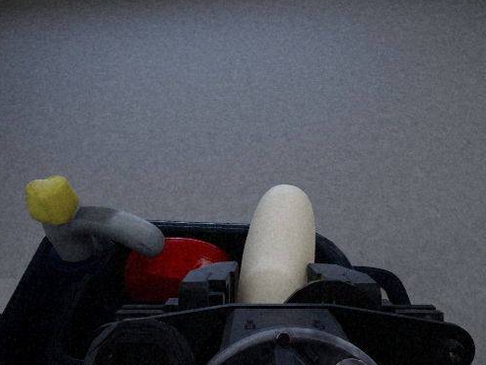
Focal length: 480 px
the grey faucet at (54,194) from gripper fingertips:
116 mm.
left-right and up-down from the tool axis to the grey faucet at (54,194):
Left by 103 mm; up by 38 mm.
